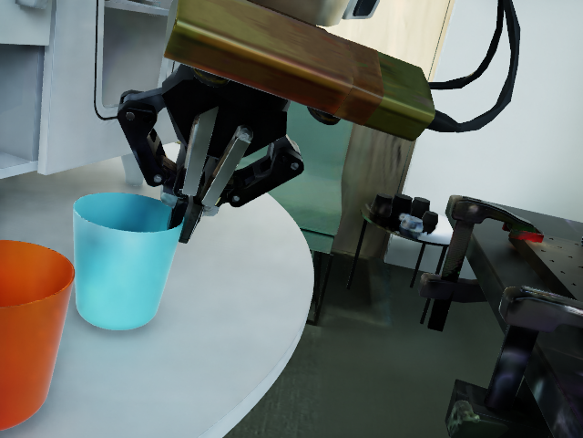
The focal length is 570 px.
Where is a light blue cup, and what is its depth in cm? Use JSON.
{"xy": [142, 255], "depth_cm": 38.1}
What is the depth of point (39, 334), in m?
0.283
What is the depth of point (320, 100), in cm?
27.0
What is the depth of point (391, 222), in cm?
214.8
